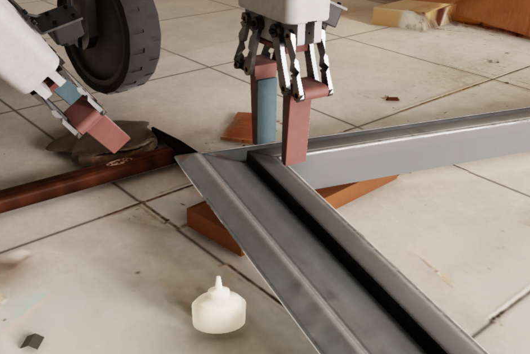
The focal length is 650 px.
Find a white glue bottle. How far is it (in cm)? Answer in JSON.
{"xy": [227, 307], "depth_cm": 42.0}
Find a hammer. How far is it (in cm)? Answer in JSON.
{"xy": [97, 177], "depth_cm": 62.2}
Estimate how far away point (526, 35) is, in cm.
119.0
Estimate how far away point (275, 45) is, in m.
0.498
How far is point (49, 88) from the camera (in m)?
0.527
